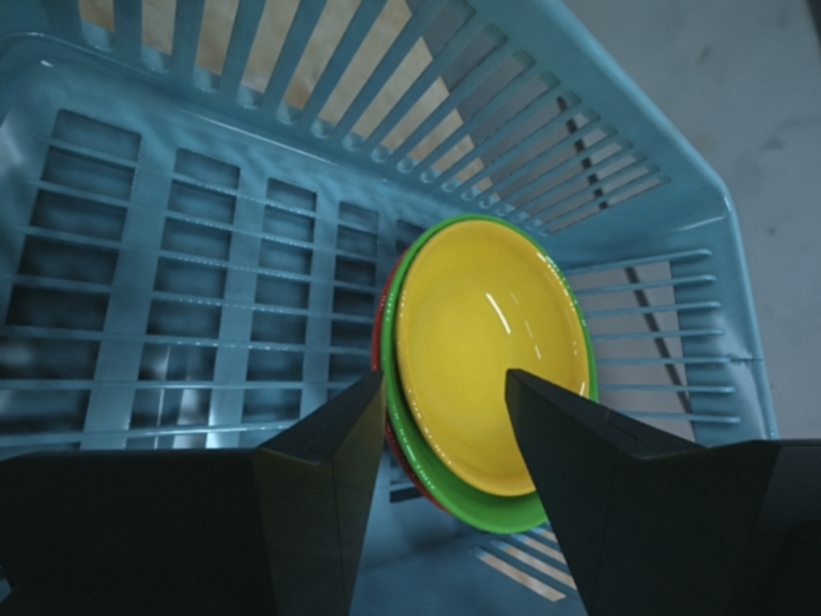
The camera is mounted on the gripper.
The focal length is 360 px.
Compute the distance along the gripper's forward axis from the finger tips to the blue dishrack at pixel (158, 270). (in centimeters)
7.9
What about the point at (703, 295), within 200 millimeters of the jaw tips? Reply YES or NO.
NO.
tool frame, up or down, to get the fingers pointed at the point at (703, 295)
down
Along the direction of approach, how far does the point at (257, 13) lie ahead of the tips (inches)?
3.0
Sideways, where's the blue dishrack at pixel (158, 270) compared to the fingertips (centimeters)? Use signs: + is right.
-13.5
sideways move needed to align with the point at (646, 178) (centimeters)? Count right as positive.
15.8
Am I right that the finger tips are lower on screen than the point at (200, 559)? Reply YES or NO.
NO.
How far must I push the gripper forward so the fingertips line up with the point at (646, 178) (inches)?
6.9
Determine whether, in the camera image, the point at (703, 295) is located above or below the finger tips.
Above.
